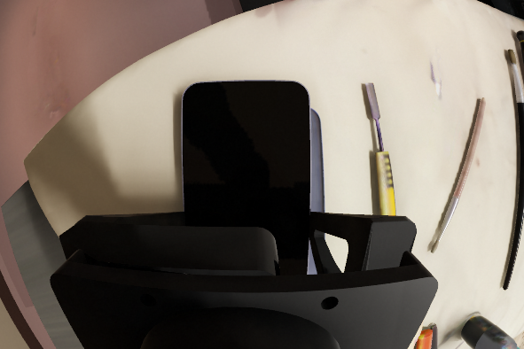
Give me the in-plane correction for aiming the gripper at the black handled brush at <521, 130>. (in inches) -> Right by 11.1 in / up by 3.1 in
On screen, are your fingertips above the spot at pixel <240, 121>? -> No
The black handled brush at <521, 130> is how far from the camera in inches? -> 6.1 in
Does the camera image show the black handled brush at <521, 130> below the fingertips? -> No
